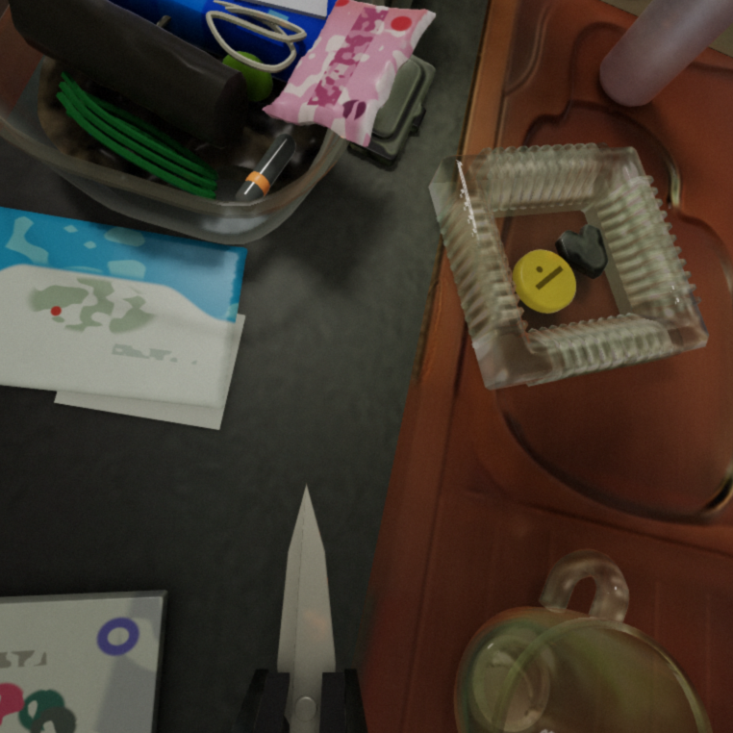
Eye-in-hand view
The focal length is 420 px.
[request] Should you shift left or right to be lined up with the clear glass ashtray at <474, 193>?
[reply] Right.
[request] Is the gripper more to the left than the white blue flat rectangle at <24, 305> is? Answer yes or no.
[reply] No.
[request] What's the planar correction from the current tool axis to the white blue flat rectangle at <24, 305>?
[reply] Left by 0.173 metres, up by 0.160 metres.
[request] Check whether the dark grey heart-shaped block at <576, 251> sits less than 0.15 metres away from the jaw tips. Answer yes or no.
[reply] No.
